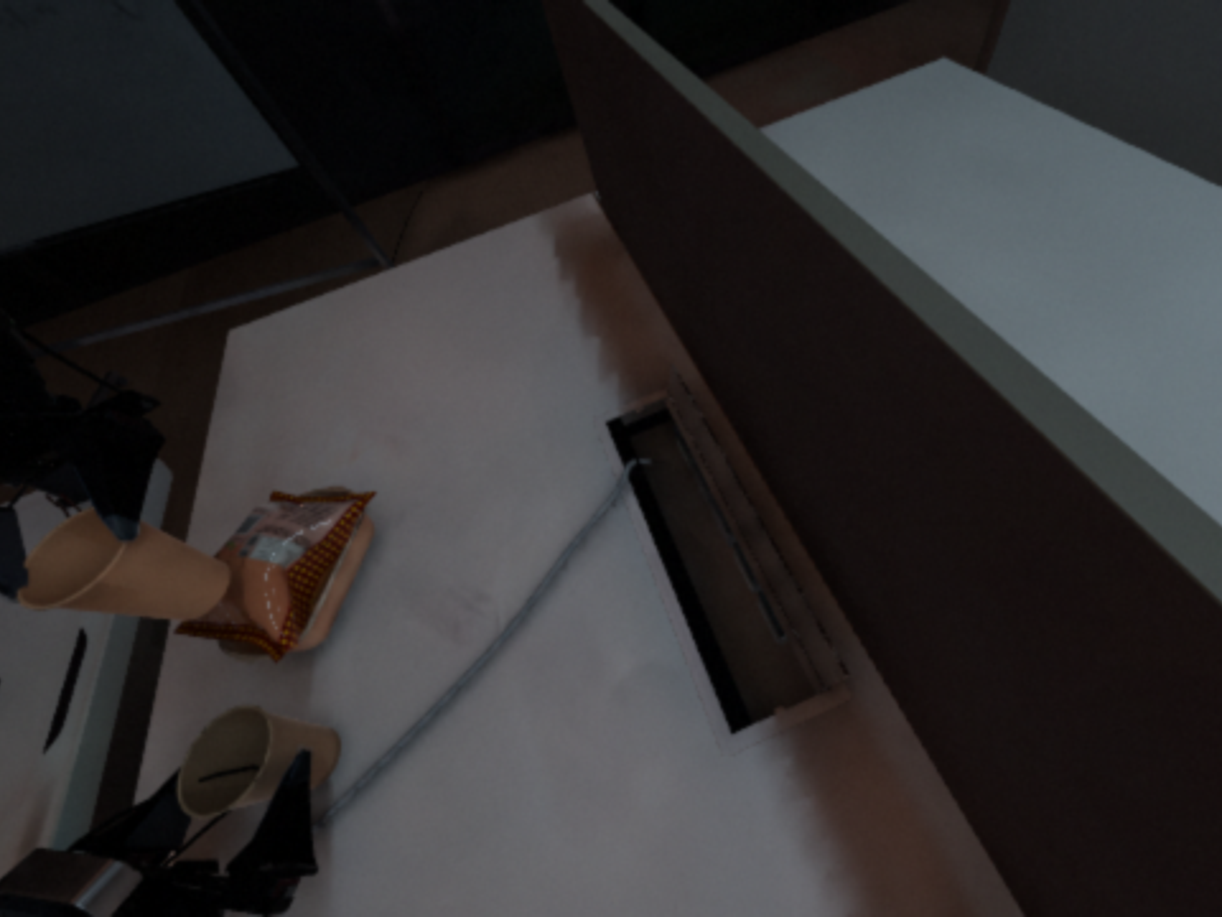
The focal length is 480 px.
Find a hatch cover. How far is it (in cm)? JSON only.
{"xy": [808, 650], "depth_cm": 42.4}
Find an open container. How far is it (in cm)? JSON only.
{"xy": [337, 592], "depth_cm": 52.1}
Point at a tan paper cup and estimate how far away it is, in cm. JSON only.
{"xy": [278, 747], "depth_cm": 39.0}
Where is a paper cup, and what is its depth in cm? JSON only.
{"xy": [143, 576], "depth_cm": 35.0}
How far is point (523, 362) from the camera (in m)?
0.695
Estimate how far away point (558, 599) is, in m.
0.502
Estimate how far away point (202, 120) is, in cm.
123.5
